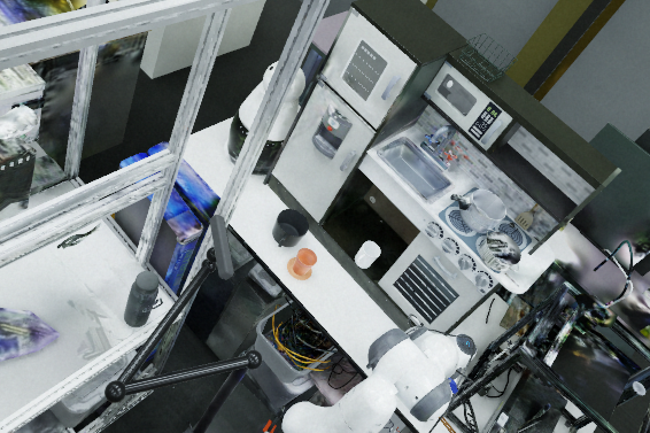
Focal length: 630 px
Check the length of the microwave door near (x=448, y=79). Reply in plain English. 27 cm end to end.
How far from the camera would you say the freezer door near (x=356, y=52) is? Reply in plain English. I'd say 201 cm.
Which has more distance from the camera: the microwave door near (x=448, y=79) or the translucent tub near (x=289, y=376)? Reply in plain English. The translucent tub is the farther one.
